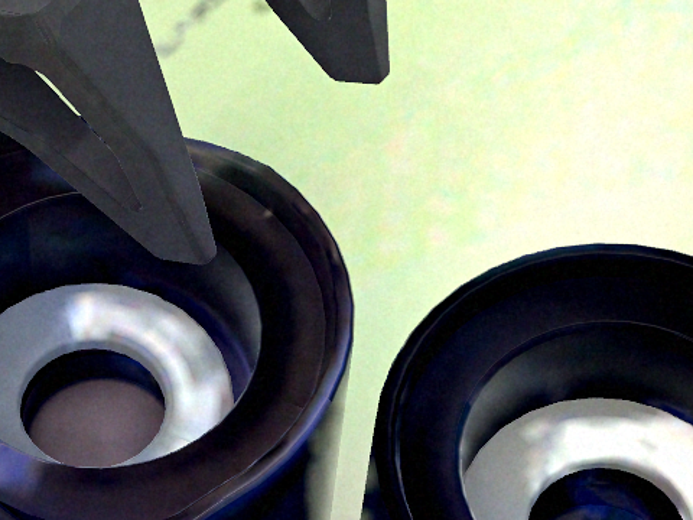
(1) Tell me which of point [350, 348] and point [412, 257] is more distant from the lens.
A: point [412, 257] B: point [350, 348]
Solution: A: point [412, 257]
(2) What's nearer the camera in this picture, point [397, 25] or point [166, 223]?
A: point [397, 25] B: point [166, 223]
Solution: B: point [166, 223]
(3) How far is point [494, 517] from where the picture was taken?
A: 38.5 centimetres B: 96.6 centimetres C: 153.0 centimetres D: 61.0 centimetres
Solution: D: 61.0 centimetres
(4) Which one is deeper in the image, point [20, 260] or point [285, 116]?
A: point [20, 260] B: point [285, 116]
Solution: B: point [285, 116]
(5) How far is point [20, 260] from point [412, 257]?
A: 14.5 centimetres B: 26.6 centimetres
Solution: A: 14.5 centimetres
